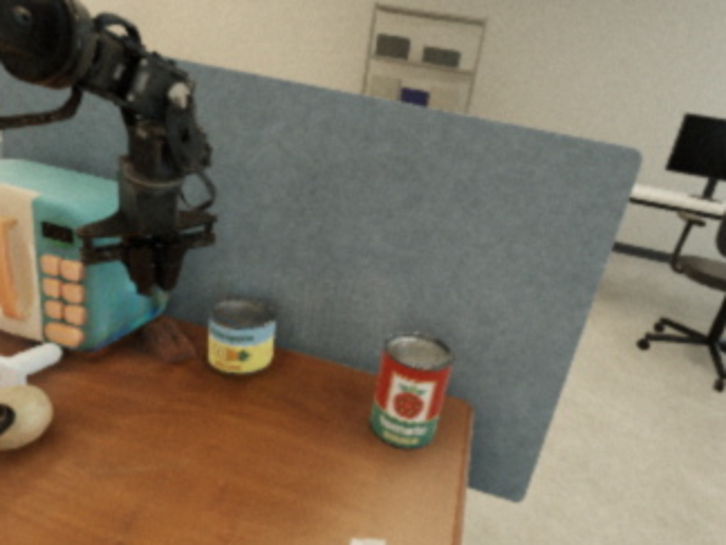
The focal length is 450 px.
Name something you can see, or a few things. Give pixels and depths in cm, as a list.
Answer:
- chocolate bar (178, 346): 46.8 cm

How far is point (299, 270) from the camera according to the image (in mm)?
485

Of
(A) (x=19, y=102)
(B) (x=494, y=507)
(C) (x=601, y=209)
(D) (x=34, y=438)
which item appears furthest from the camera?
(B) (x=494, y=507)

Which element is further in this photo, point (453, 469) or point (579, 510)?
point (579, 510)

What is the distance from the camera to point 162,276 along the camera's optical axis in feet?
1.234

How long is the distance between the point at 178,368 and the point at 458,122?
0.353 m

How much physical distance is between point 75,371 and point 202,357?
0.355ft

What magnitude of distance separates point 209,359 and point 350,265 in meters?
0.172

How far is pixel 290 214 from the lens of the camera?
468mm

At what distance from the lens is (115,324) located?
1.485ft

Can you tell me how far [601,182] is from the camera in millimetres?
375

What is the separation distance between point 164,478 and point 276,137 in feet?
1.008

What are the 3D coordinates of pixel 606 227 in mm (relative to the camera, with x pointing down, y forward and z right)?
(-40, 384, 216)

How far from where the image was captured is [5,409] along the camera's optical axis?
1.036ft

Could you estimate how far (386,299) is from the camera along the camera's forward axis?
1.529ft

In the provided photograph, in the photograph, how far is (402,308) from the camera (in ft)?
1.522

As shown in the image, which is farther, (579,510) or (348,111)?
(579,510)

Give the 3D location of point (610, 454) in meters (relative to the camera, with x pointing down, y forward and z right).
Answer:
(0.593, 1.435, 0.819)
